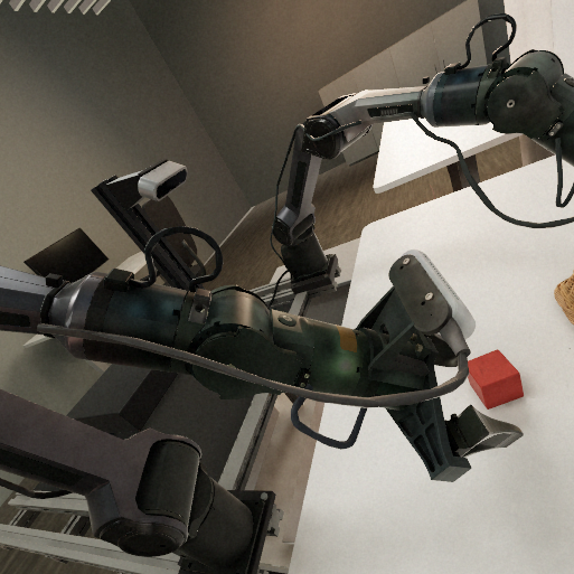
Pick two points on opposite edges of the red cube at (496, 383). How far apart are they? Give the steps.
Real size ≈ 6.9 cm
Edge pixels: (485, 353), (504, 403)
Size in pixels = √((504 - 485)² + (403 - 353)²) = 53 px
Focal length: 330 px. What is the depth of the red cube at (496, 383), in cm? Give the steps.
Depth = focal length · real size / size in pixels = 330 · 6.9 / 53 = 43.0 cm
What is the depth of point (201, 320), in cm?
20.4
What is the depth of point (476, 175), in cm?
139.7
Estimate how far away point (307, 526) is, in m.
0.44
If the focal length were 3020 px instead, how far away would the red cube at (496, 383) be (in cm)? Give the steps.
Depth = focal length · real size / size in pixels = 3020 · 6.9 / 53 = 393.2 cm
